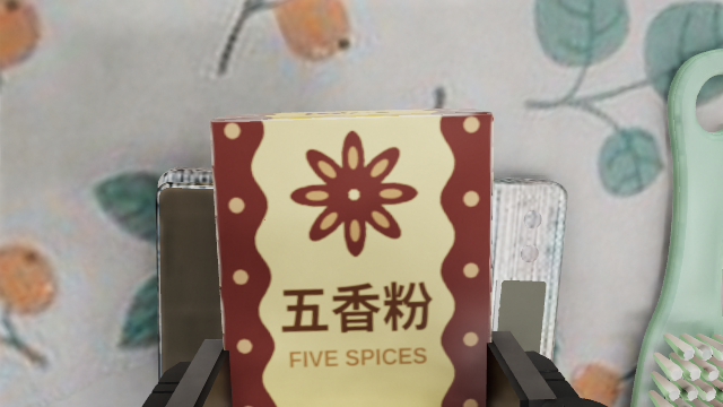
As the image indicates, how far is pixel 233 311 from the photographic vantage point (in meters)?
0.141

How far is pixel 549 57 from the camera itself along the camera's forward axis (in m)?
0.212

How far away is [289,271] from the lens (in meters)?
0.140

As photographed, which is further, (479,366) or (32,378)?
(32,378)

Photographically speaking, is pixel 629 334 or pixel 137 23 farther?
pixel 629 334

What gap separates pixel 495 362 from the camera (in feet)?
0.446

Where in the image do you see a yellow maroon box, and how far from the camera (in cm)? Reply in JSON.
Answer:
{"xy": [325, 197], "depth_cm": 13.8}

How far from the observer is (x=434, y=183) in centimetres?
13.8

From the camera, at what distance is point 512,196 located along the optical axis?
21.1cm

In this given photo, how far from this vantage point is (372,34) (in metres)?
0.208

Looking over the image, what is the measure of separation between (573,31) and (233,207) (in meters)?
0.130

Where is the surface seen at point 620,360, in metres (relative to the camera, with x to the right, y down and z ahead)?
(0.089, 0.054, 0.233)

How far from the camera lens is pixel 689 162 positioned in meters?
0.215

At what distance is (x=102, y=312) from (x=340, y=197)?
12.1 centimetres

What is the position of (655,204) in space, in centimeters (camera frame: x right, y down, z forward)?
(9.7, 0.0, 22.3)

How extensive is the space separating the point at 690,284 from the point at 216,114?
0.163m

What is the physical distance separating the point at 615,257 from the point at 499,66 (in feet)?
0.246

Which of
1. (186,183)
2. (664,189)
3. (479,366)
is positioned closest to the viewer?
(479,366)
